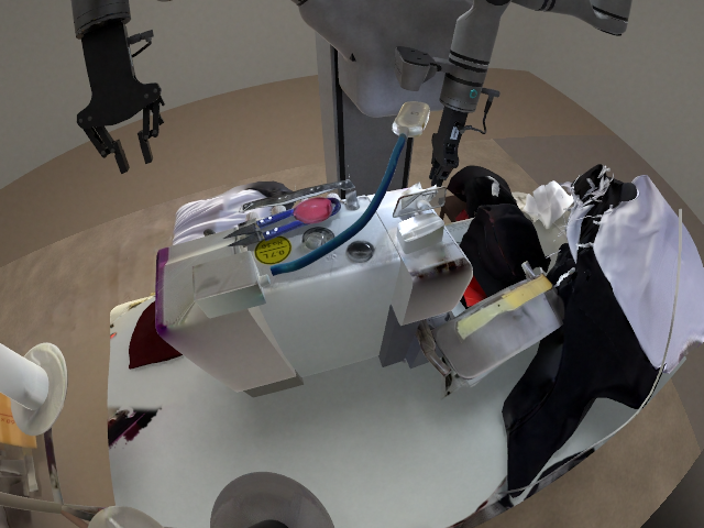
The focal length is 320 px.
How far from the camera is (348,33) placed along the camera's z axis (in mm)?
419

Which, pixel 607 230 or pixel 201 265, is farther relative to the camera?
pixel 607 230

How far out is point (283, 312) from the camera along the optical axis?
0.940ft

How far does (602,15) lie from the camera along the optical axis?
10.03 inches

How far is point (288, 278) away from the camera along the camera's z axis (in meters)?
0.26

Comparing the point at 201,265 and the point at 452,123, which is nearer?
the point at 201,265

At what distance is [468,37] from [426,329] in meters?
0.38

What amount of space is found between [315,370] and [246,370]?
0.12 metres

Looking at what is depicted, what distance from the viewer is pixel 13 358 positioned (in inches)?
7.86

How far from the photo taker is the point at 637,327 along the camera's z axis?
0.982ft

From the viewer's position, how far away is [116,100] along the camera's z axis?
0.21m

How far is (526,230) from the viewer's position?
499 mm

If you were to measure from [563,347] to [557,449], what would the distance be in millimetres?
159

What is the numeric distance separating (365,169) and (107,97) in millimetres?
716

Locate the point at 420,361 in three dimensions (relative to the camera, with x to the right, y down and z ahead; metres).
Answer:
(0.101, 0.142, 0.448)

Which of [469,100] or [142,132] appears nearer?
[142,132]

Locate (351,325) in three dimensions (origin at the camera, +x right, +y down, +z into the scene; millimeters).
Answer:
(-1, 67, 350)

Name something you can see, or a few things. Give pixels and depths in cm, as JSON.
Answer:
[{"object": "white thread cone", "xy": [19, 386], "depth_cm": 19.7}, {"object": "blue handled thread snips", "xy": [309, 208], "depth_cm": 29.9}, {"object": "white cloth", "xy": [551, 208], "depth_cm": 63.7}, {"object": "work lamp", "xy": [411, 118], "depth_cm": 30.0}]
